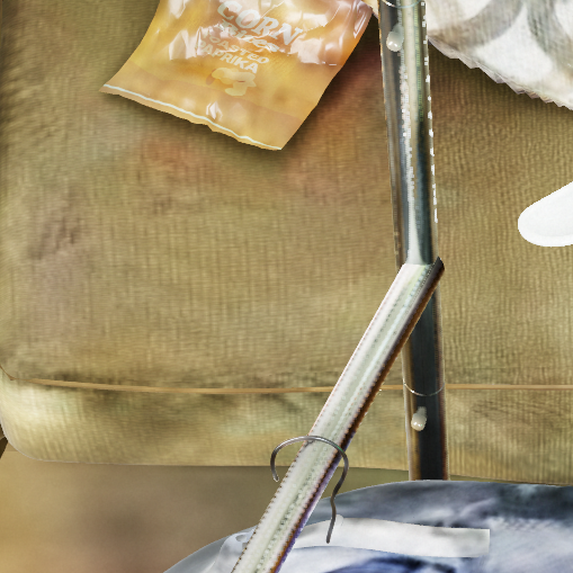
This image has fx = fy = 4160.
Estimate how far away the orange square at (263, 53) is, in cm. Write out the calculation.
Physical size ≈ 13.2 cm
Edge pixels: (155, 14), (333, 78)
Apparent size = sqrt((333 - 155)^2 + (78 - 14)^2) = 189 px
Distance = focal length * physical size / apparent size = 4160 * 13.2 / 189 = 290.5 cm
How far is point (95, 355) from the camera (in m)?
2.749
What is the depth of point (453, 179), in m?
2.772
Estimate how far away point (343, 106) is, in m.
2.815
